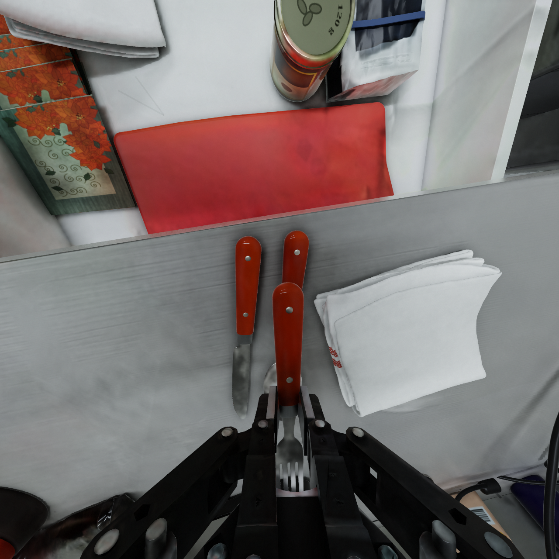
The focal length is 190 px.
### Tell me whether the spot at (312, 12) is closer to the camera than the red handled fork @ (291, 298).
no

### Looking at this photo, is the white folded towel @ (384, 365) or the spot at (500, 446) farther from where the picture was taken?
That would be the spot at (500, 446).

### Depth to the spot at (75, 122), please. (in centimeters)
About 24 cm from the camera.

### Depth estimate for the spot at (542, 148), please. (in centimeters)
The camera is 57 cm from the spot at (542, 148).

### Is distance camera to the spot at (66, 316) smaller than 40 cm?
yes

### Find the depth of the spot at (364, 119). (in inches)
About 11 in.

